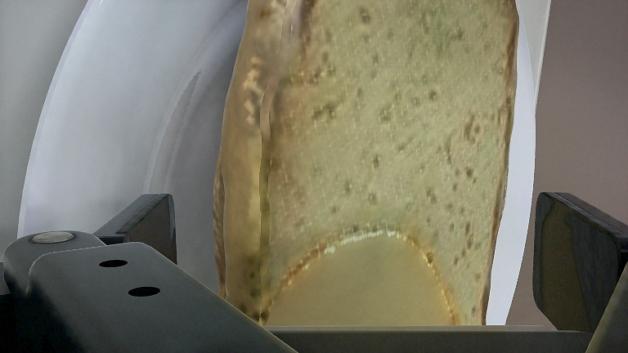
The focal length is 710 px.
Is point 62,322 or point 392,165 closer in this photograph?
point 62,322

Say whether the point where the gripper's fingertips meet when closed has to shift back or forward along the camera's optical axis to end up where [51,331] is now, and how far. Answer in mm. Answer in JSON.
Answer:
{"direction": "back", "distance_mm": 84}

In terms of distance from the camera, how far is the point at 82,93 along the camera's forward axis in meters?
0.141

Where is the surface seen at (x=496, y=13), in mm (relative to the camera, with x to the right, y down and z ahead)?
(54, -48, 207)

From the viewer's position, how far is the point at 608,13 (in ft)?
1.412

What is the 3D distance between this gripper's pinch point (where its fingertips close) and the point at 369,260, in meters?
0.036

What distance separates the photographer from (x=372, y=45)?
0.166 m

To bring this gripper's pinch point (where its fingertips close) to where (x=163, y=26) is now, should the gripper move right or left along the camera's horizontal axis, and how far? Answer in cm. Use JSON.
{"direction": "left", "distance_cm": 4.1}

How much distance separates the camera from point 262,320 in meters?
0.151

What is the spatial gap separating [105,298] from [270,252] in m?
0.096

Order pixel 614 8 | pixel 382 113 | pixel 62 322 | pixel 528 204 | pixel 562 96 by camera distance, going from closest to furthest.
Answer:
pixel 62 322, pixel 382 113, pixel 528 204, pixel 562 96, pixel 614 8

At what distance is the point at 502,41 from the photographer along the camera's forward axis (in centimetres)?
21.2

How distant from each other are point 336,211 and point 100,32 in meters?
0.065

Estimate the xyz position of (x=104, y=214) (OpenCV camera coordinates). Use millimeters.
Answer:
(-45, 8, 151)

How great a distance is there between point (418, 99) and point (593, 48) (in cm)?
27.9

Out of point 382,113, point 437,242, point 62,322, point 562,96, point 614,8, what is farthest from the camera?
point 614,8

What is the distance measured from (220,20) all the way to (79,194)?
0.057 m

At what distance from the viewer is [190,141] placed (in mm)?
189

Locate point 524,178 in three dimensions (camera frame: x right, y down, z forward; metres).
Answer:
(0.089, 0.001, 0.298)

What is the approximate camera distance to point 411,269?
192 millimetres

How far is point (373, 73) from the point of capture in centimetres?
16.8

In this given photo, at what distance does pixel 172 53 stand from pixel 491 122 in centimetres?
10.2

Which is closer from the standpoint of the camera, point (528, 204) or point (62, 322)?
point (62, 322)

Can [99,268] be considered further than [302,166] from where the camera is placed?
No

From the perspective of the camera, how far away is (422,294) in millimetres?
198

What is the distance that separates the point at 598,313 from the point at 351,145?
74 mm

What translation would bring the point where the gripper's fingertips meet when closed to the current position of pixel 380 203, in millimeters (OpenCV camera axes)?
(8, -6, 35)
